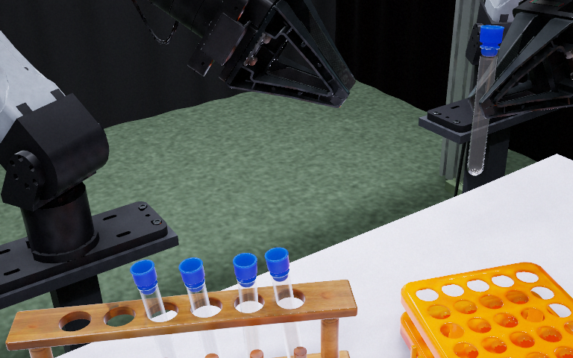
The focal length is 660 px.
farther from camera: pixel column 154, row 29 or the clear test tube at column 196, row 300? Pixel column 154, row 29.
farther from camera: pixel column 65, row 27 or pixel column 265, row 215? Pixel column 65, row 27.
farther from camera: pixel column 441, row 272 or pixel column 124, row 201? Pixel column 124, row 201.
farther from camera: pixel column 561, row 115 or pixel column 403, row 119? Pixel column 403, row 119.
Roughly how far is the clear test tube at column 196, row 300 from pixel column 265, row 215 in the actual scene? ~137 centimetres.
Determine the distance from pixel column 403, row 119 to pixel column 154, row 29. ~93 centimetres.
